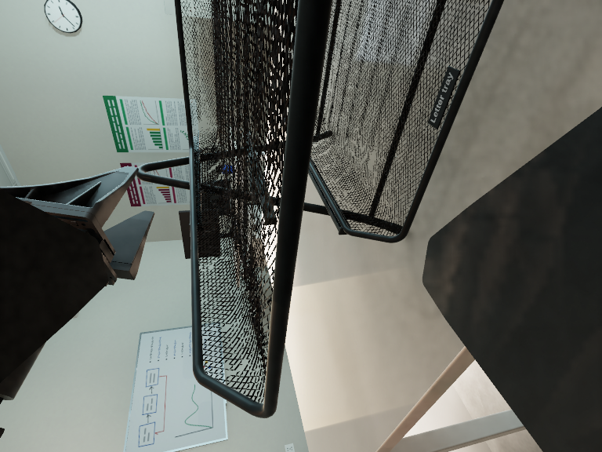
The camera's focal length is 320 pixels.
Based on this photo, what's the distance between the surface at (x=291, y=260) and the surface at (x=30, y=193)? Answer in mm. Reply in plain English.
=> 293 mm
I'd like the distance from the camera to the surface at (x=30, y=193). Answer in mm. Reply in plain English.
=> 273 mm, roughly.
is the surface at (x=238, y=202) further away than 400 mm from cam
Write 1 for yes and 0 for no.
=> 0
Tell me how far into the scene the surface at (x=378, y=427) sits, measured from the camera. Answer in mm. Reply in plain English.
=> It's 437 mm away.
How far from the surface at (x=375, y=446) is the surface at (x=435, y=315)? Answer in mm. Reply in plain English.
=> 263 mm
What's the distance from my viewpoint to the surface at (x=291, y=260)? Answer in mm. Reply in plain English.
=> It's about 89 mm away.
